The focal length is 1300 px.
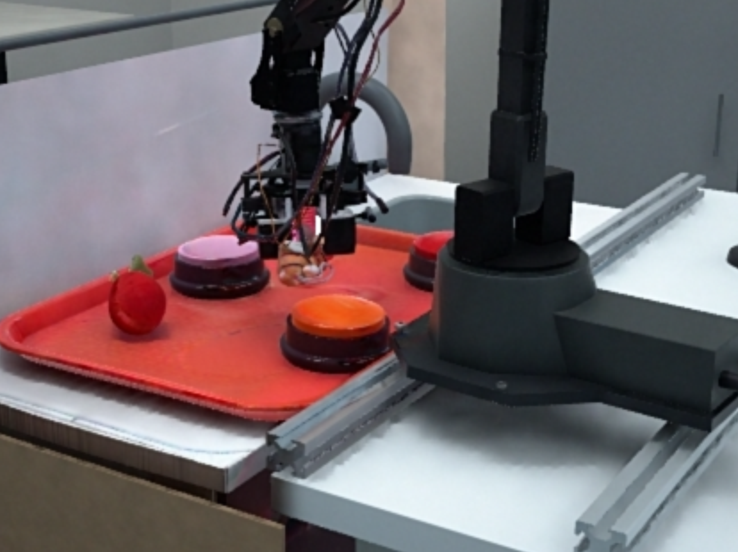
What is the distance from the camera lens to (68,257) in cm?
109.9

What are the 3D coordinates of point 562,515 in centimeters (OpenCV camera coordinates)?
(11.1, 13.8, 75.3)

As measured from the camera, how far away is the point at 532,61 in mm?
809

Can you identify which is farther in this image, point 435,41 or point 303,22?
point 435,41

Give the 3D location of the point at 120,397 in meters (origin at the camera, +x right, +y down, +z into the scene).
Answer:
(-0.176, 0.086, 0.921)

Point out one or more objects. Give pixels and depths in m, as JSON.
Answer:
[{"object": "orange button", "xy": [314, 323], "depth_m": 0.949}, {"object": "red plush fruit", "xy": [148, 300], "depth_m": 1.002}, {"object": "pink button", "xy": [198, 269], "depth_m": 1.095}]

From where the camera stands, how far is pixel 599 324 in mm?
798

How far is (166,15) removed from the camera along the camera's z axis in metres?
1.14

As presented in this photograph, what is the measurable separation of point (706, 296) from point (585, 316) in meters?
0.34

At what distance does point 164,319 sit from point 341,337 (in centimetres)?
18.1

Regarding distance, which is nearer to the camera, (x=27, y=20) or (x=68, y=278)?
(x=68, y=278)

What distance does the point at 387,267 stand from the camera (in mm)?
1187

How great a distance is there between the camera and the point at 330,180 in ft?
3.33

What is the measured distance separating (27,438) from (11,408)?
28 mm

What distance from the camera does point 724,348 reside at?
769 millimetres

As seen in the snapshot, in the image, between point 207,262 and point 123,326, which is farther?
point 207,262

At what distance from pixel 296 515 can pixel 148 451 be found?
4.61 inches

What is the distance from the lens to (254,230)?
1.28 meters
